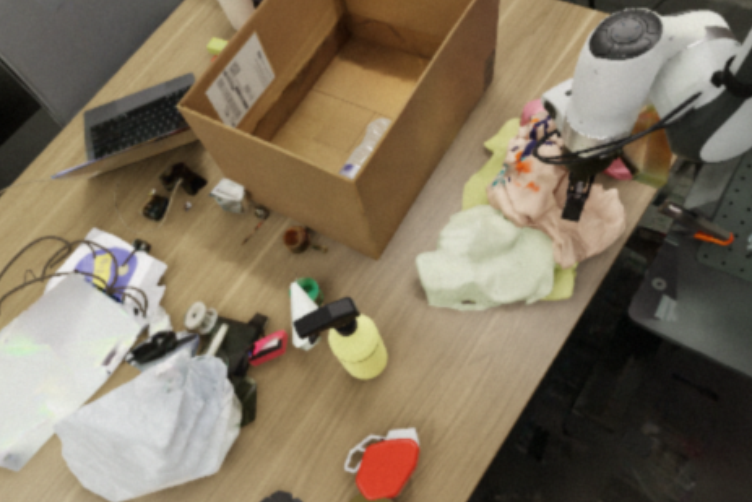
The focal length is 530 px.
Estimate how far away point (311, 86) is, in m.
1.166
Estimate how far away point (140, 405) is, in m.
0.722
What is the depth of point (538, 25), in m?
1.114
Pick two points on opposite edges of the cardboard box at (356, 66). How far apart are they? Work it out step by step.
Physical span ~ 43.7 cm
Opposite edges: (258, 4), (459, 132)
Span in pixels = sqrt((459 - 258)**2 + (132 - 4)**2) = 238 px
